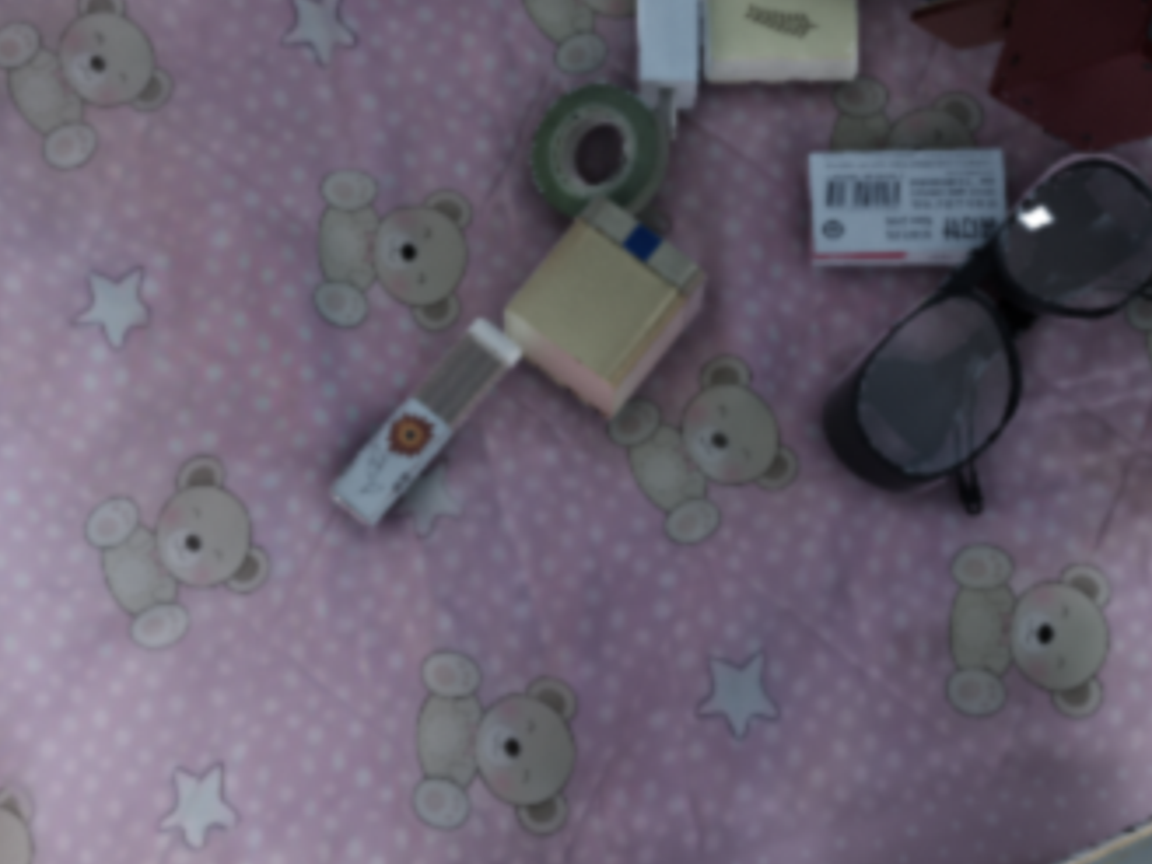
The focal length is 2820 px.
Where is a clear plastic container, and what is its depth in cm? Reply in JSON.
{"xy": [467, 376], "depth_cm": 97.9}
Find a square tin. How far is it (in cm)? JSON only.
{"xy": [572, 309], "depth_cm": 94.7}
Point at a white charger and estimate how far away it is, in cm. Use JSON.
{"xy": [670, 85], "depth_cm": 99.2}
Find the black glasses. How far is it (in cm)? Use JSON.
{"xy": [1125, 229], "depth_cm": 98.3}
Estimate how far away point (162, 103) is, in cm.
101.6
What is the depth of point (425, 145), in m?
1.014
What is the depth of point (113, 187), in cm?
101.2
